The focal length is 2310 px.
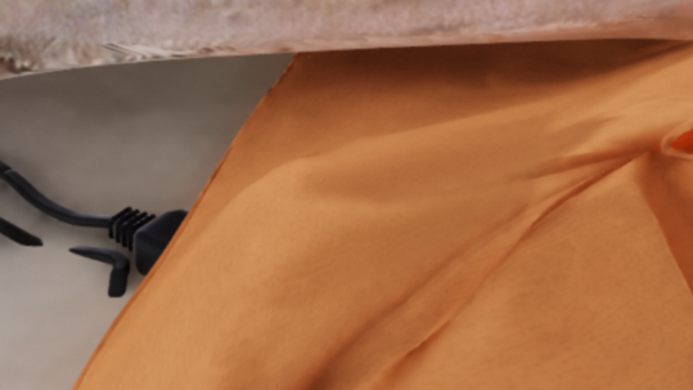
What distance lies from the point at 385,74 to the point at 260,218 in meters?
0.12

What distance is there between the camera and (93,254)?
2.061 ft

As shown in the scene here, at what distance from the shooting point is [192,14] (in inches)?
22.74

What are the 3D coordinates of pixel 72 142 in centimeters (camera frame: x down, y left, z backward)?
(-1.5, 7.9, -67.8)

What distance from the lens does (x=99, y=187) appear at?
2.152ft

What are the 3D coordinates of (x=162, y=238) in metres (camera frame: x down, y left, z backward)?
(0.012, 0.048, -0.614)

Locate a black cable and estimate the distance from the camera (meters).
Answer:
(151, 229), 0.618 meters

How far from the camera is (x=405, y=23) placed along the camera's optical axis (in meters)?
0.57

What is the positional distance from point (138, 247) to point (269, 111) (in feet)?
0.17

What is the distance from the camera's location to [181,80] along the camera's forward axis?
27.61 inches

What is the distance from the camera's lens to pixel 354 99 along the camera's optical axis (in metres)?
0.59

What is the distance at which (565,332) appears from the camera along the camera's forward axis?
1.477ft

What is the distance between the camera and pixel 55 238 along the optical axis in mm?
637
